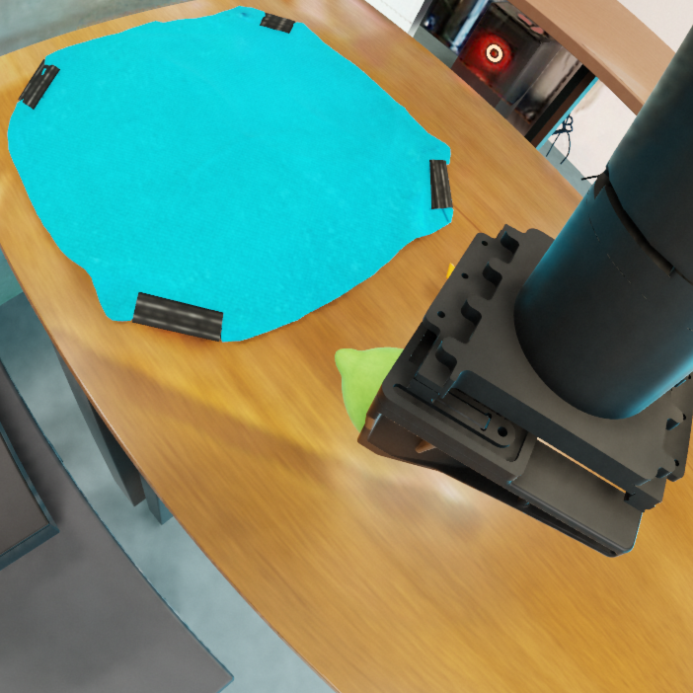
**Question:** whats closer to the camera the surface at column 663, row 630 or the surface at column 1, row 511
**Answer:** The surface at column 1, row 511.

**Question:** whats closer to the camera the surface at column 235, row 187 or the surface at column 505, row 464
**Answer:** The surface at column 505, row 464.

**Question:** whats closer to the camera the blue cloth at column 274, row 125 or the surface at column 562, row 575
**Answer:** The surface at column 562, row 575.

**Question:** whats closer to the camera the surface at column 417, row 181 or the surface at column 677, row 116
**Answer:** The surface at column 677, row 116.

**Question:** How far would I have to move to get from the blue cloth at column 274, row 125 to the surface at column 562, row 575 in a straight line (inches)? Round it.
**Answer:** 15 inches.

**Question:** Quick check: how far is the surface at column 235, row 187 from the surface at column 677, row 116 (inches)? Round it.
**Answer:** 12 inches.

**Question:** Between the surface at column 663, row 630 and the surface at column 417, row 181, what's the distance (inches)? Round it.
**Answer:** 16 inches.

